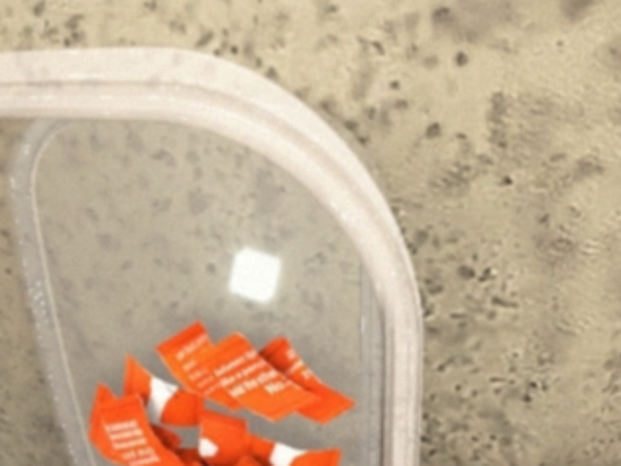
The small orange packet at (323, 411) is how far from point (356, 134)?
about 77 mm
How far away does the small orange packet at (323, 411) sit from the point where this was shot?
about 174 mm
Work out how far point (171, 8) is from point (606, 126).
about 105 mm
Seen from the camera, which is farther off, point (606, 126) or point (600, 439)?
point (600, 439)
